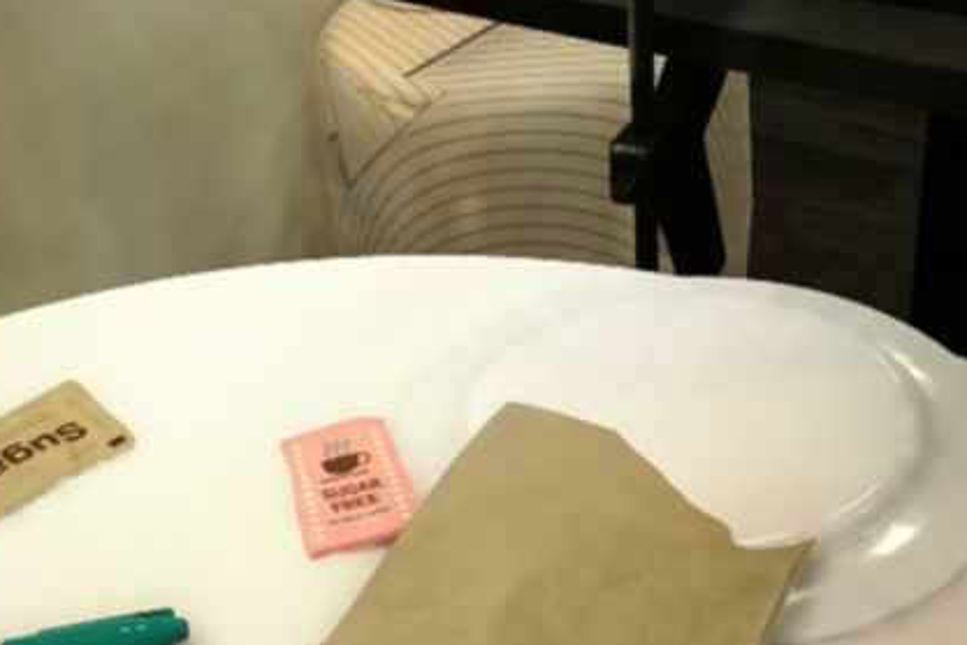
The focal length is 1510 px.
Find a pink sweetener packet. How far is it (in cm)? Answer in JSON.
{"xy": [349, 474], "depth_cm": 47.1}
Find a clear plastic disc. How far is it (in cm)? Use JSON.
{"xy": [808, 421], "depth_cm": 44.9}
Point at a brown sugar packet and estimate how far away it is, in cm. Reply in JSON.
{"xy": [31, 462], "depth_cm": 49.7}
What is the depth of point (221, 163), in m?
1.613
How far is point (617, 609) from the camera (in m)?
0.402
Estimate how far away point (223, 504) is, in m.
0.472
